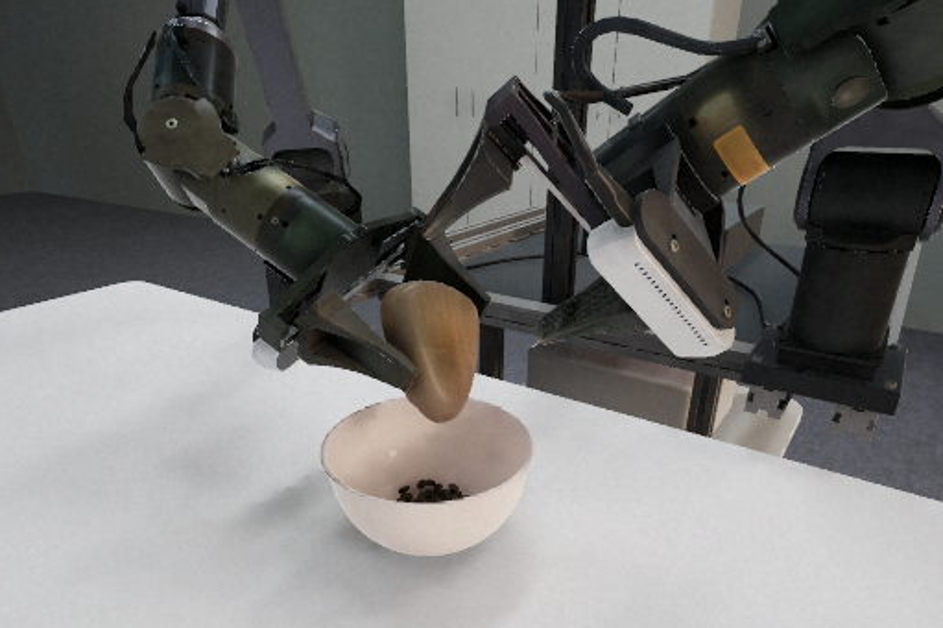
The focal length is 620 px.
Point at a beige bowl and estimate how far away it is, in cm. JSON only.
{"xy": [473, 444], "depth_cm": 49.6}
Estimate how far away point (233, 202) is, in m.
0.415
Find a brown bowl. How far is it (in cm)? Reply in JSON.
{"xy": [441, 318], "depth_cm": 41.2}
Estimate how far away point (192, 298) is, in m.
0.980
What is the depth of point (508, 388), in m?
0.673
